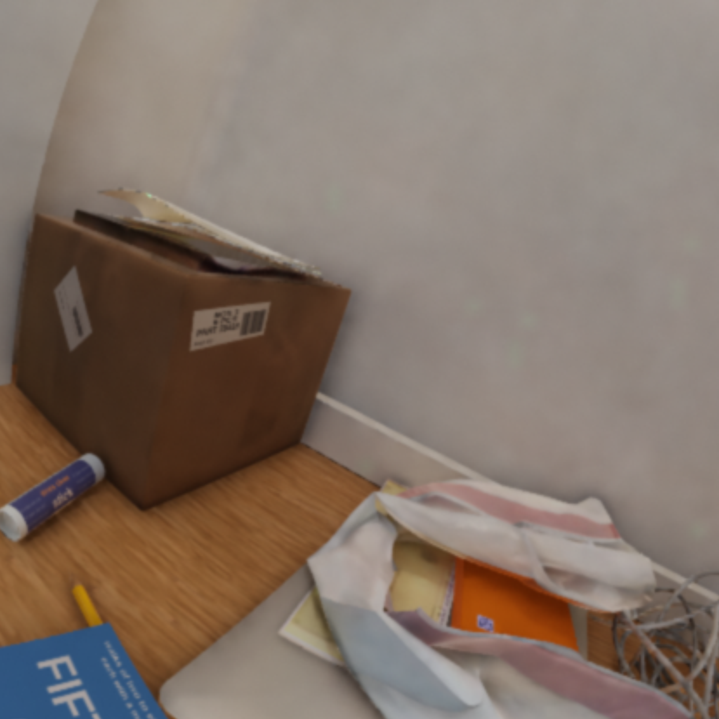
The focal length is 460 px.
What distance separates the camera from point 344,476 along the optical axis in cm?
43.3

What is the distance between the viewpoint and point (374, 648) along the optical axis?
7.28 inches

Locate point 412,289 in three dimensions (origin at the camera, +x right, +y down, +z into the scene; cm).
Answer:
(5.0, -6.6, 42.4)

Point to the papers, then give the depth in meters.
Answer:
[223,261], 0.267 meters

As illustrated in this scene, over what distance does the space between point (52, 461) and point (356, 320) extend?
1.000 feet

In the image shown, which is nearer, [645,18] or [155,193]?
[645,18]

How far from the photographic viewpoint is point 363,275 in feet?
1.450

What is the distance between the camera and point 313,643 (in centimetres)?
20.7

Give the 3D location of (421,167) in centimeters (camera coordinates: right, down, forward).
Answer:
(6.2, -18.2, 40.7)

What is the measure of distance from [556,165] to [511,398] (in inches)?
8.40

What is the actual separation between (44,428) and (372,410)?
1.012 feet

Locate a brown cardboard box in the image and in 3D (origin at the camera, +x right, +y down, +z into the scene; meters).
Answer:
(183,349), at (-0.103, -0.006, 0.253)

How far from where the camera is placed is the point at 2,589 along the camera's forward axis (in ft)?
0.539

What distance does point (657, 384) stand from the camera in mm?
342

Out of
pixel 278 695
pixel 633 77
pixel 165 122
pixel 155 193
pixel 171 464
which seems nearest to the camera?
pixel 278 695

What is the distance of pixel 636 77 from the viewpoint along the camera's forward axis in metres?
0.313

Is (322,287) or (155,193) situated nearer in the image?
(322,287)

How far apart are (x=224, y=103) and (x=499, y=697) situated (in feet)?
2.039

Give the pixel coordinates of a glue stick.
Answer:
(59,497)

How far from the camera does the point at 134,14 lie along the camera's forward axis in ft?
1.084
